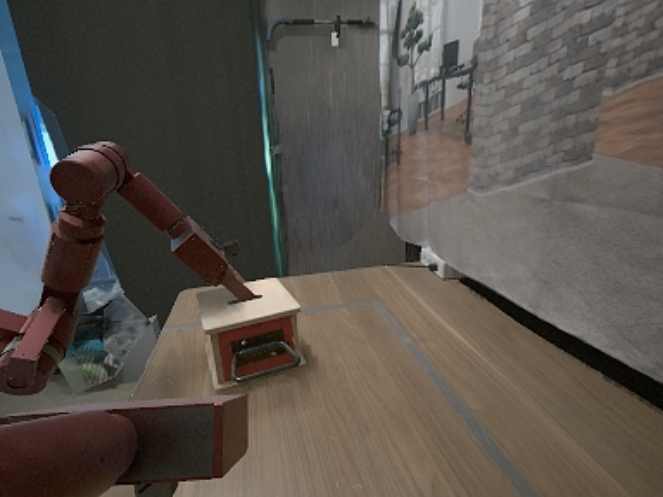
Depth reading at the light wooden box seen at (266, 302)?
~60.1 cm
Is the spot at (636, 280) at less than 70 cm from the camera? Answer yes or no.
yes
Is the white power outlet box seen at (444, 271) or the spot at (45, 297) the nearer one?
the spot at (45, 297)
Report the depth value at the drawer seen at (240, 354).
~55.5 cm
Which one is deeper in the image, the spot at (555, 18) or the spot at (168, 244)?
the spot at (168, 244)
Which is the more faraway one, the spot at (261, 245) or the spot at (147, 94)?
the spot at (261, 245)
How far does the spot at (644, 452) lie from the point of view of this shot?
~42.5 cm
